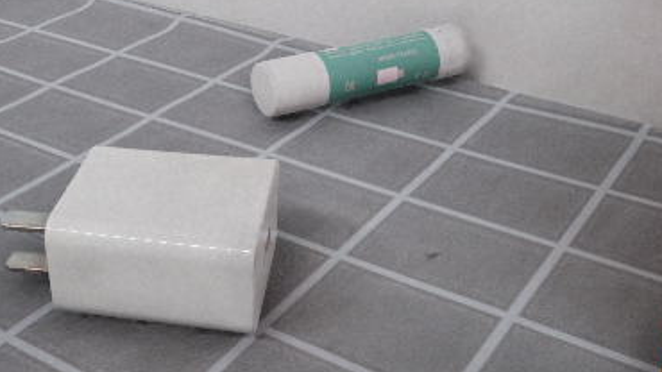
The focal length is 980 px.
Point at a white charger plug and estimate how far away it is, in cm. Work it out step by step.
Location: (170, 217)
Edge pixels: (3, 215), (275, 248)
Span in pixels = √((275 − 3)² + (248 − 215)²) = 274 px
Actual span ≈ 6.8 cm
Distance = focal length × actual span / span in pixels = 980 × 6.8 / 274 = 24.3 cm
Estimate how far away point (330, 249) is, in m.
0.268
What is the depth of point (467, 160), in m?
0.314
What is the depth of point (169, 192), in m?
0.239
